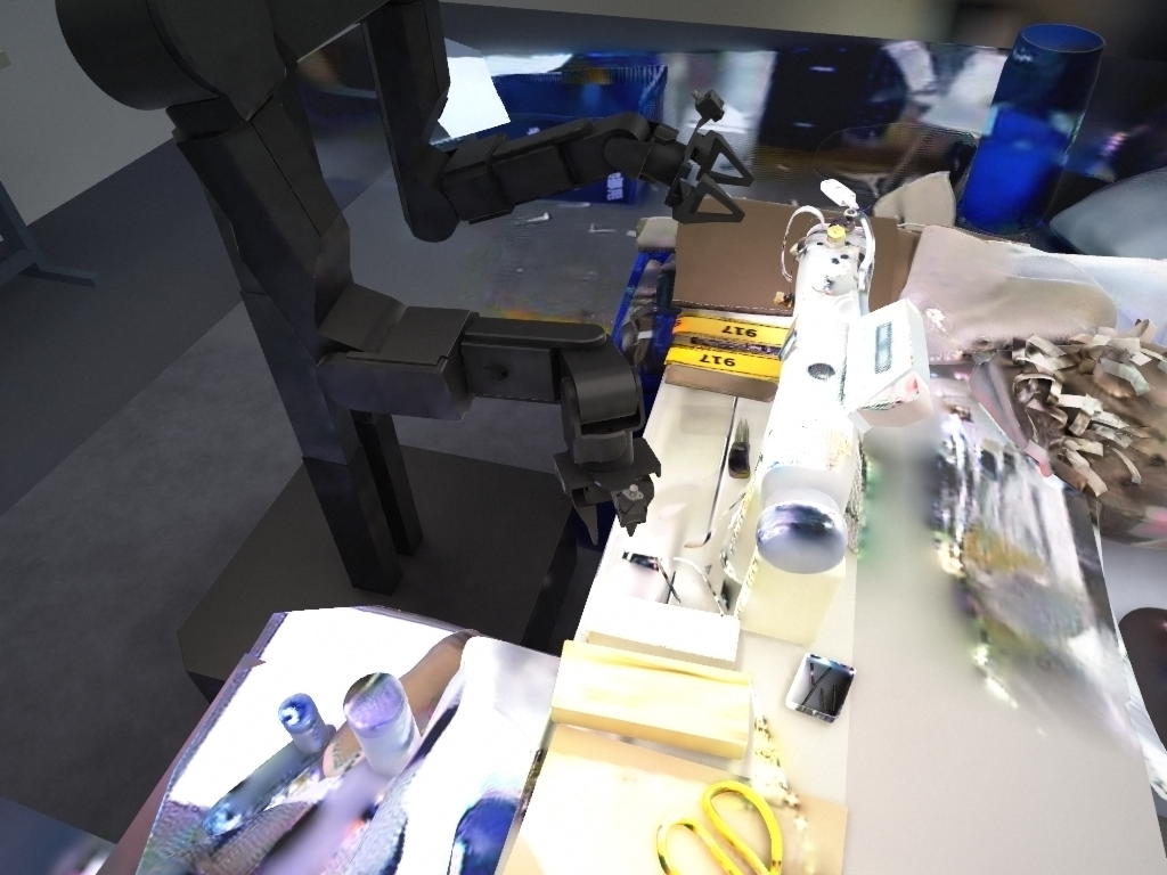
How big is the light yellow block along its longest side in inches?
~7.2 in
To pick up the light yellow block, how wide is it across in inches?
~3.1 in
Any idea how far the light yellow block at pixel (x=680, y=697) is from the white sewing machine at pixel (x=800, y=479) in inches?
~9.2 in
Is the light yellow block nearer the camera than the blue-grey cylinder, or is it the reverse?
The light yellow block
